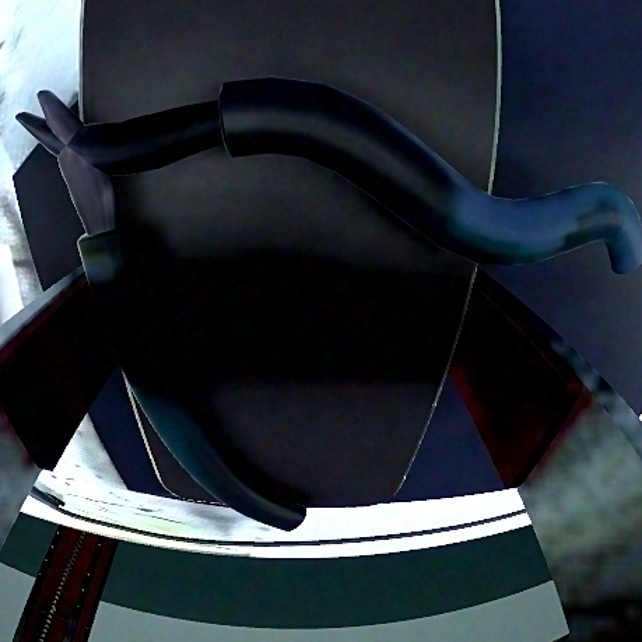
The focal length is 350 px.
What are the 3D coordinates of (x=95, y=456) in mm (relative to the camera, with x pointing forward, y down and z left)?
(163, 81, 130)

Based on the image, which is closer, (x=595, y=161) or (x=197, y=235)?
(x=197, y=235)

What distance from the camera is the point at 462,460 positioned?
0.170 meters

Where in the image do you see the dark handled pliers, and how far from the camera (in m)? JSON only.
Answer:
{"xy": [385, 153], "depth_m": 0.048}

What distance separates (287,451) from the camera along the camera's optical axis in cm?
8.9

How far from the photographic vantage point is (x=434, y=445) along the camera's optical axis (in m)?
0.161

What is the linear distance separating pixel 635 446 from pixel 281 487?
93 millimetres

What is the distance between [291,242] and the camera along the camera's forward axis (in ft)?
0.204

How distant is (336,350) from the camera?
7.4cm

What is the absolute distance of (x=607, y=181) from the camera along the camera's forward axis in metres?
0.101

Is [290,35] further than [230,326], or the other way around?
[230,326]

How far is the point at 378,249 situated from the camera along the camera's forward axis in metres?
0.064

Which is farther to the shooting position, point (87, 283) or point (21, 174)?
point (21, 174)

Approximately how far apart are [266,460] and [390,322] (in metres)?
0.052

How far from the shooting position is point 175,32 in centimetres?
4.1

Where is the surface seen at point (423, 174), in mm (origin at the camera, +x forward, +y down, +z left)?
(50, -23, -17)

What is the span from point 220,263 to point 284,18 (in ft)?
0.153

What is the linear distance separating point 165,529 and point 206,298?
22.9 centimetres
